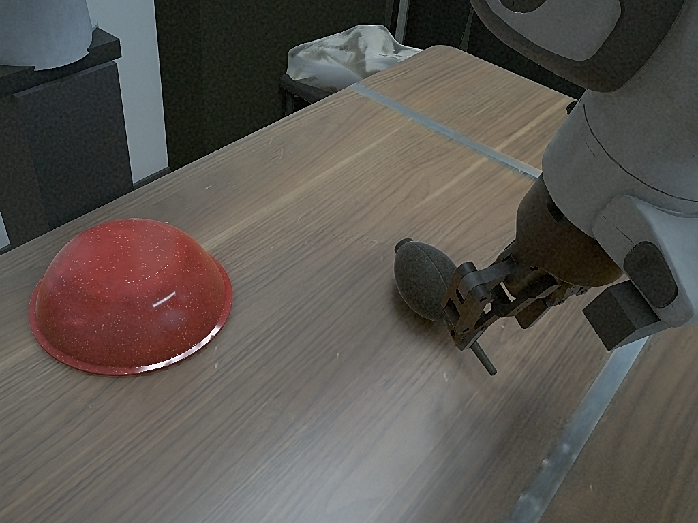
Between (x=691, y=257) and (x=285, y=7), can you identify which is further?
(x=285, y=7)

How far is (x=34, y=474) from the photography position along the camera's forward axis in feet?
1.438

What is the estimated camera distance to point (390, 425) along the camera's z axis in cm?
49.7

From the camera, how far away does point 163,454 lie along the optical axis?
1.506ft

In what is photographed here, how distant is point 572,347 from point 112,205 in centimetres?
45.0

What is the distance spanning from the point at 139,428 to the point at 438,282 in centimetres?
25.5

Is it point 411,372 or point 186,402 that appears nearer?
point 186,402

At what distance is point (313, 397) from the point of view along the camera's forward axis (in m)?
0.508

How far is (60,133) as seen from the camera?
0.850 meters

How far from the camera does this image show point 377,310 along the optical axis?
58.4cm

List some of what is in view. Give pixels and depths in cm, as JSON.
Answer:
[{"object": "red bowl", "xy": [176, 309], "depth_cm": 51.1}]

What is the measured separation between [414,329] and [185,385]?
0.641 ft

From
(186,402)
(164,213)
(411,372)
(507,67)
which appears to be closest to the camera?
(186,402)

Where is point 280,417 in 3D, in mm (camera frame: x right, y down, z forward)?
(-51, 115, 492)

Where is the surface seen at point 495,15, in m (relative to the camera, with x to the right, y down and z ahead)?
(0.067, -0.112, 0.303)

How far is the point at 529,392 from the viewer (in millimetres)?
534

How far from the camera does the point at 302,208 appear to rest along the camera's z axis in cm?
68.0

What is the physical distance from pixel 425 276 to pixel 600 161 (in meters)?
0.246
